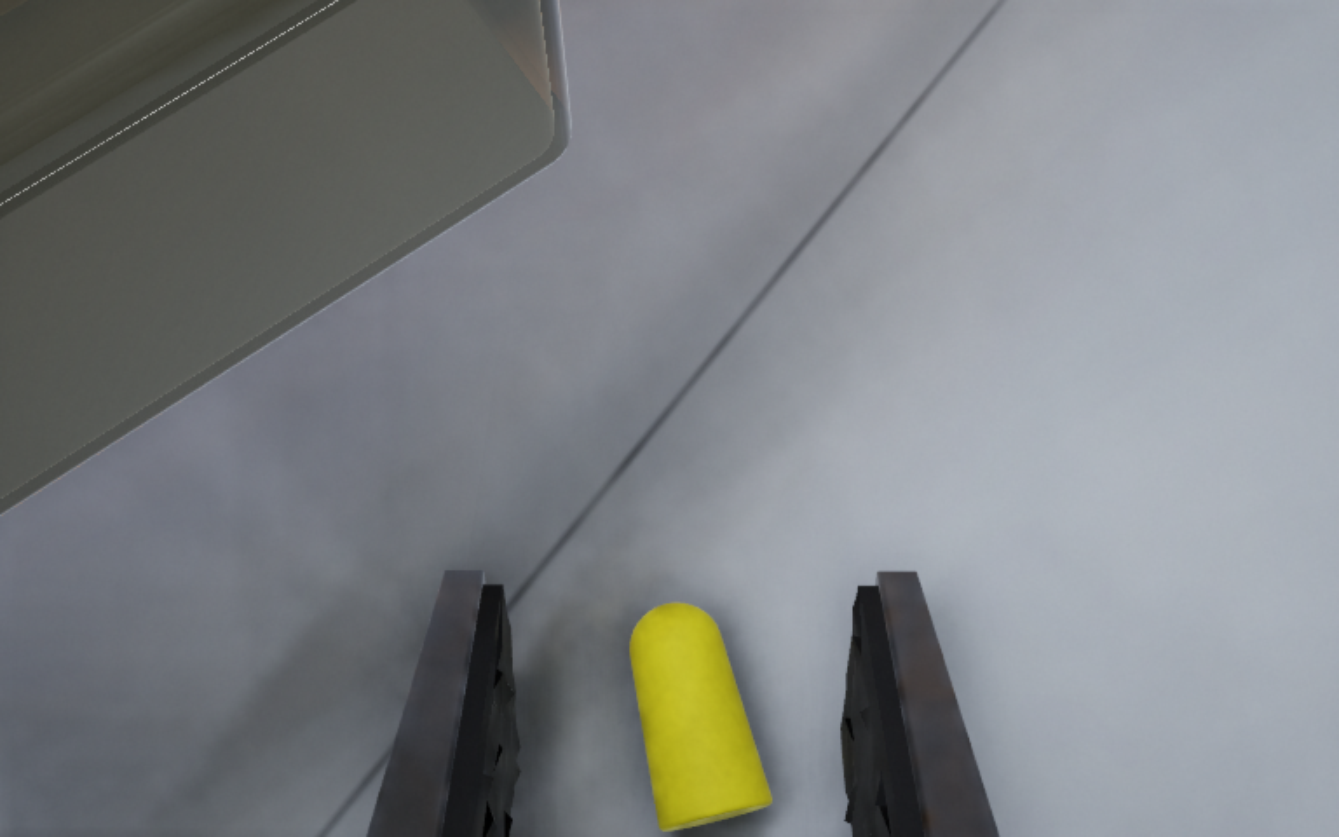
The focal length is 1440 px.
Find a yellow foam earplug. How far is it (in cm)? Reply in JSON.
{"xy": [684, 717], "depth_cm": 15.4}
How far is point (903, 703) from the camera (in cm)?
13.0
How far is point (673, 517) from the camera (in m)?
0.17
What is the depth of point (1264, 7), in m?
0.19
